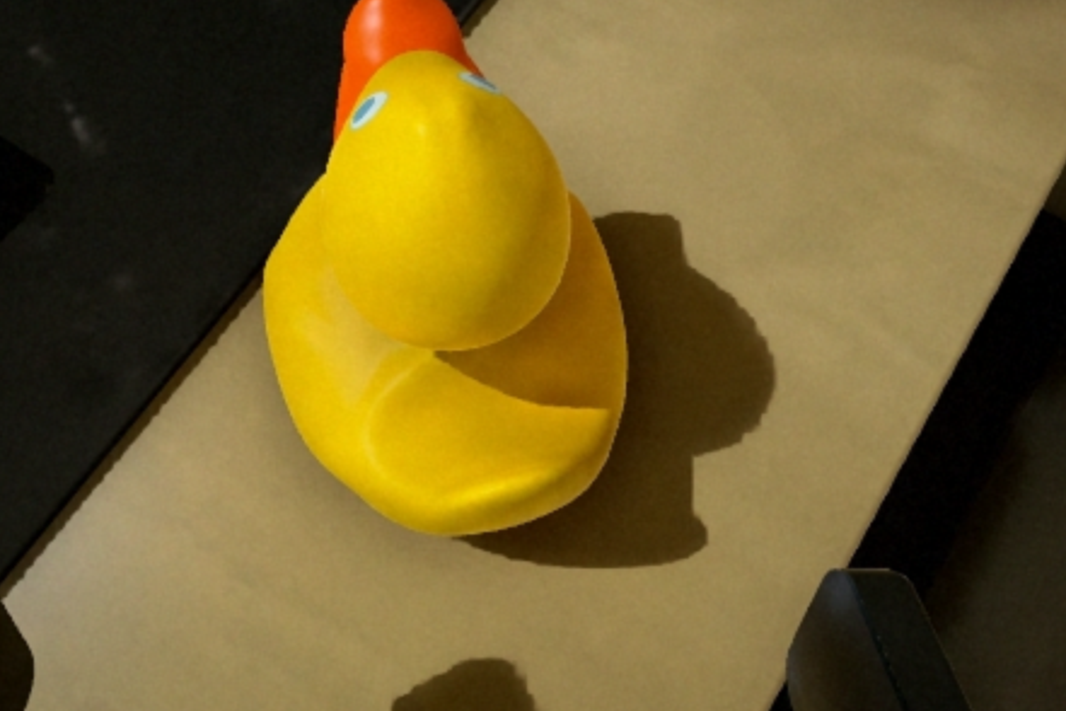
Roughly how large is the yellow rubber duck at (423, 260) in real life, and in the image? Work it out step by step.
Actual size ≈ 7.4 cm
Edges: (345, 26), (512, 526)
Size in pixels = √((512 − 345)² + (526 − 26)²) = 527 px
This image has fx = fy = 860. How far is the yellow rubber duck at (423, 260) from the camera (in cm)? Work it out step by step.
Distance from the camera = focal length × actual size / size in pixels = 860 × 7.4 / 527 = 12.1 cm
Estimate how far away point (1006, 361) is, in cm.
94.5
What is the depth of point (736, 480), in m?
0.157
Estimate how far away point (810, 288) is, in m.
0.168
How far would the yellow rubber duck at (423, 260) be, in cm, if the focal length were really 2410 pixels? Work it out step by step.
Distance from the camera = focal length × actual size / size in pixels = 2410 × 7.4 / 527 = 33.8 cm
